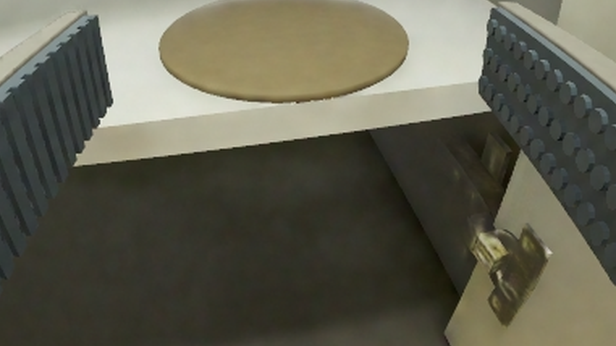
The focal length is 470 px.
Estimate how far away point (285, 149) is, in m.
0.432
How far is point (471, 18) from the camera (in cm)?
20.3
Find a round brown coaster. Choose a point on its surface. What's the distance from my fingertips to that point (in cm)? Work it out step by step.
Where the fingertips would meet: at (293, 31), depth ≈ 9.9 cm
Round brown coaster: at (236, 49), depth ≈ 17.1 cm
Forward = object depth - fingertip depth = 17.1 - 9.9 = 7.2 cm
Right of the fingertips ≈ -1.9 cm
Down from the fingertips ≈ -0.5 cm
Total distance = √(forward² + right² + down²) = √(7.2² + (-1.9)² + (-0.5)²) = 7.5 cm
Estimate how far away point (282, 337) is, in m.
0.269
